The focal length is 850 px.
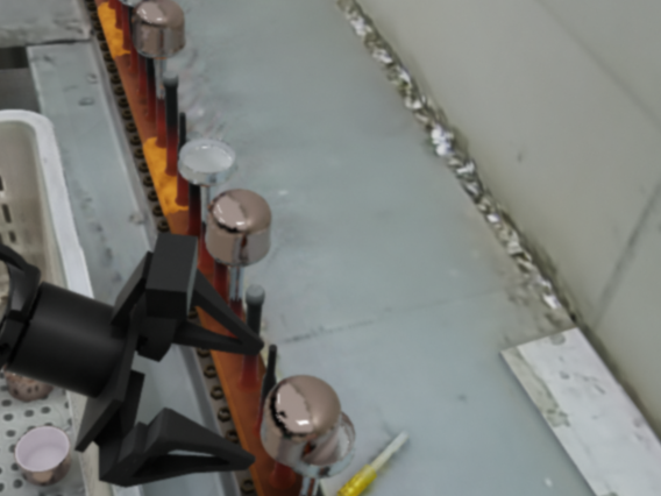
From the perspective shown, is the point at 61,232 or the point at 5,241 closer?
the point at 61,232

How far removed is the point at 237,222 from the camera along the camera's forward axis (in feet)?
2.24

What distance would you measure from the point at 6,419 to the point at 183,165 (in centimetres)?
40.4

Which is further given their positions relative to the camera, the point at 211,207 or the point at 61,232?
the point at 61,232

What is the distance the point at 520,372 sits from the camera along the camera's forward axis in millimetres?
875

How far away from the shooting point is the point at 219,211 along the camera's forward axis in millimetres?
689

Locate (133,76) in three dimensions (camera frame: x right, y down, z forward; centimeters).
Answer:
(-25.2, -22.0, 110.1)

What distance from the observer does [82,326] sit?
0.50 meters

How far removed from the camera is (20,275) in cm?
48.8

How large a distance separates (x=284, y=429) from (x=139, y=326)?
0.392ft

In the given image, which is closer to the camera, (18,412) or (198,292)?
(198,292)

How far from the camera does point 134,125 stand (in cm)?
106.5

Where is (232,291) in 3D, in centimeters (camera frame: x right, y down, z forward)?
(-8.8, 3.9, 76.7)

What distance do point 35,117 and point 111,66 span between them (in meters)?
0.29

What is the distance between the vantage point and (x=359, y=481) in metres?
0.76

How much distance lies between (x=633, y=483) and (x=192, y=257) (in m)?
0.54

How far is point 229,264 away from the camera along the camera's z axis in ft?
2.33

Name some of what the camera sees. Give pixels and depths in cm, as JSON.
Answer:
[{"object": "white strip", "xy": [615, 456], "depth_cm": 81.5}, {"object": "shiny copper cap", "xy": [297, 429], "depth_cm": 55.9}]
